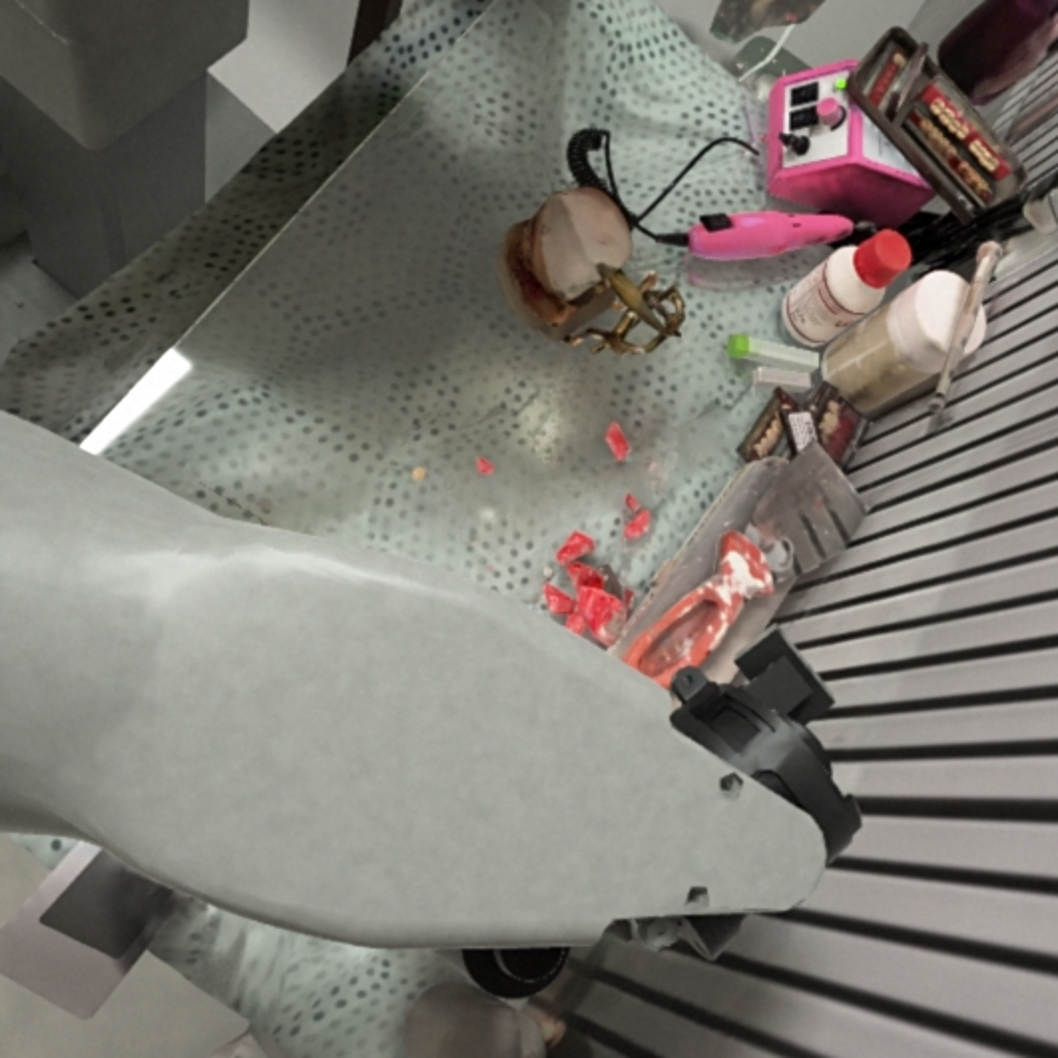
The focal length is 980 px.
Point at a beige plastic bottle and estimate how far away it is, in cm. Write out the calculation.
Position in the image: (859, 369)
Endpoints: (852, 328), (891, 398)
Apparent size = √((891 − 852)² + (398 − 328)²) = 80 px
Actual size ≈ 5.5 cm
Depth = focal length × actual size ÷ apparent size = 980 × 5.5 ÷ 80 = 67.4 cm
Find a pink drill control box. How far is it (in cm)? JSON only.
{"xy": [827, 128], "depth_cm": 69.0}
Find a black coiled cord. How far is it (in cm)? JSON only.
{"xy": [576, 160], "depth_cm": 63.4}
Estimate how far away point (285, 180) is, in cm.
65.9
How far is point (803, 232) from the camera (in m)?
0.69
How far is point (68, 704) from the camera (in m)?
0.21
